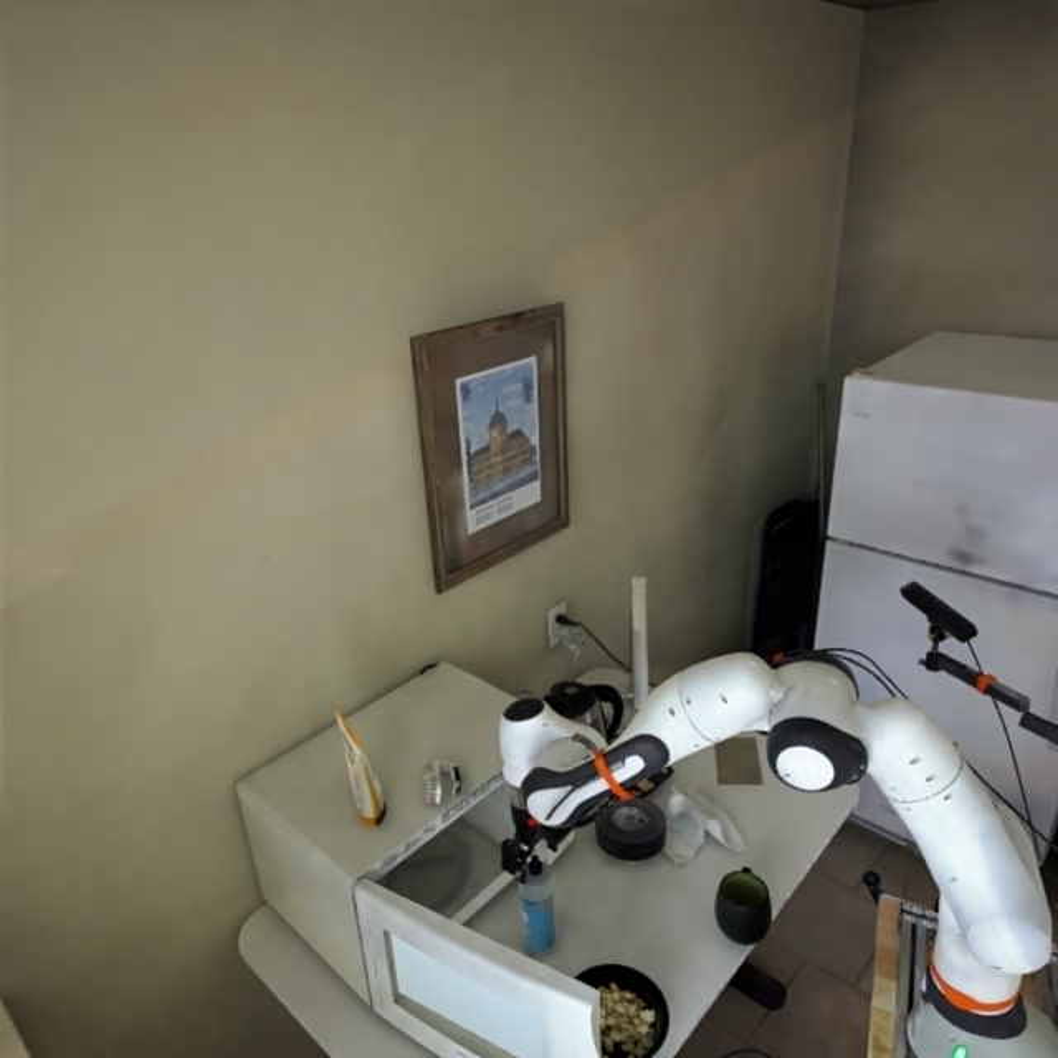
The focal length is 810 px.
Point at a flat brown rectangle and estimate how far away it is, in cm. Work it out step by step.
Position in the image: (743, 754)
Edge pixels: (715, 763), (758, 760)
Span in the image = √((758 - 715)² + (763 - 760)²) = 43 px
Physical span ≈ 10.6 cm
Depth = focal length × physical span / span in the image = 810 × 10.6 / 43 = 199.7 cm
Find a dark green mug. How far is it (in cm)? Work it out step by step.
Position in the image: (748, 905)
Edge pixels: (714, 905), (772, 905)
Span in the image = 772 - 714 = 58 px
Physical span ≈ 10.3 cm
Depth = focal length × physical span / span in the image = 810 × 10.3 / 58 = 143.8 cm
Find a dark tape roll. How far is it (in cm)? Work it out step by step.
Position in the image: (619, 838)
Edge pixels: (595, 829), (666, 829)
Span in the image = 666 - 595 = 71 px
Physical span ≈ 14.9 cm
Depth = focal length × physical span / span in the image = 810 × 14.9 / 71 = 170.0 cm
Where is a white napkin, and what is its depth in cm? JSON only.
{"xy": [701, 814], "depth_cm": 173.1}
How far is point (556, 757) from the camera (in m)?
1.252
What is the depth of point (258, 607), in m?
1.484
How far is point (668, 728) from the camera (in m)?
1.139
